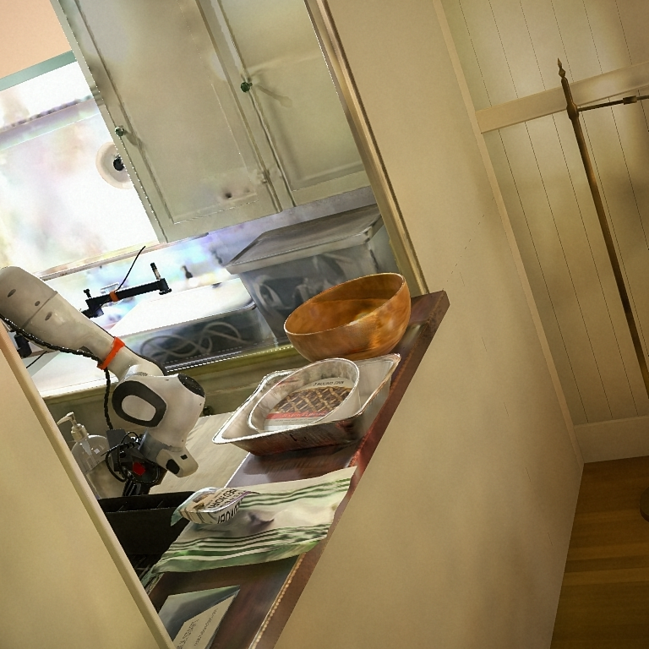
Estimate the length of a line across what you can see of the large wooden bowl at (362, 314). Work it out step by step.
Real size: about 25.6 cm
Edge pixels: (287, 336), (410, 307)
Apparent size = sqrt((410 - 287)^2 + (336 - 307)^2) = 126 px
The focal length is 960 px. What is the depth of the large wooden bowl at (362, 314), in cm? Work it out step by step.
Distance = focal length * real size / apparent size = 960 * 25.6 / 126 = 195.0 cm
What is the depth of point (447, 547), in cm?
207.2
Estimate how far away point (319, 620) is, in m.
1.533
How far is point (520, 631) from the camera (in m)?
2.401
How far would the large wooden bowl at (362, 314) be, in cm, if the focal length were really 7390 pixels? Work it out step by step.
Distance = focal length * real size / apparent size = 7390 * 25.6 / 126 = 1501.5 cm
